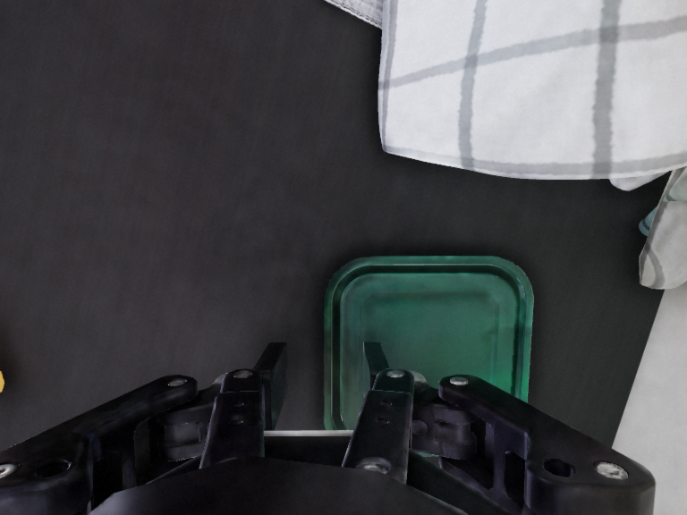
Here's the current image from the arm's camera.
Depth reading at the spot at (603, 153)?

5.0 inches.

Please compare the spot at (301, 145) and the spot at (645, 90) and say which is nearer to the camera.

The spot at (645, 90).

Checking: how far is the spot at (603, 153) from the spot at (529, 109)?

1.0 inches.

Calculate the distance from the spot at (301, 145) to the spot at (594, 48).

4.2 inches.

Compute the depth of the spot at (529, 109) in camera coordinates.

5.1 inches.

What's the distance to the spot at (594, 48) from the camera position?

4.6 inches.

